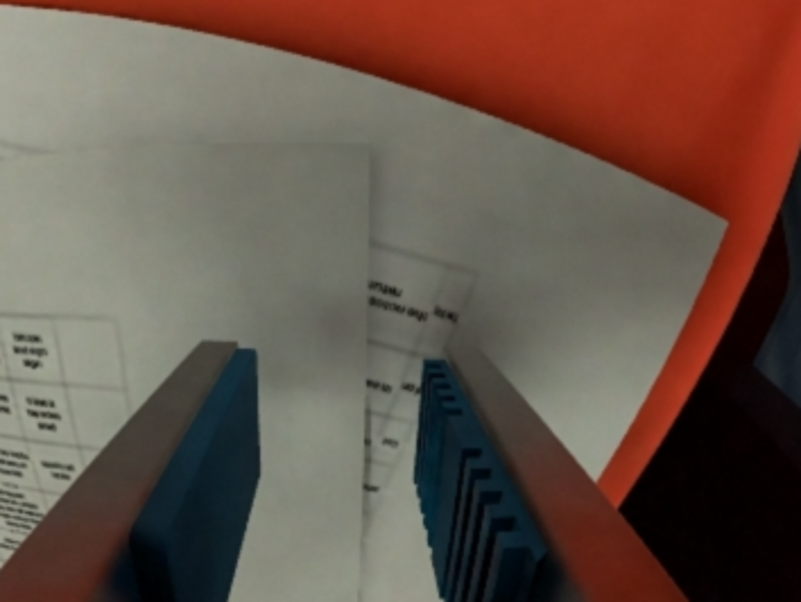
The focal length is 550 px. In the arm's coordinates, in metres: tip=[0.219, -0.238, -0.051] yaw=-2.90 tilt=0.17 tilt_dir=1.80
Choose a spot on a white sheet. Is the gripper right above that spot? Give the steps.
White sheet: at (453, 207)
Spot straight below the gripper: (339, 354)
Gap right in the image ~ 0.019 m
Gap up in the image ~ 0.027 m
Image right, in the arm's axes = (cos(yaw), sin(yaw)) = (cos(-2.90), sin(-2.90)) = (-0.971, -0.239)
Image up, in the arm's axes = (-sin(yaw), cos(yaw)) = (0.239, -0.971)
Move = gap right * image right + gap up * image up = 0.019 * (-0.971, -0.239) + 0.027 * (0.239, -0.971) = (-0.012, -0.031) m
New position = tip + move = (0.219, -0.238) + (-0.012, -0.031) = (0.207, -0.269) m
Length of the move = sqrt((-0.012)**2 + (-0.031)**2) = 0.033 m
Lined up (within 0.02 m)? 0.033 >= 0.02, so no
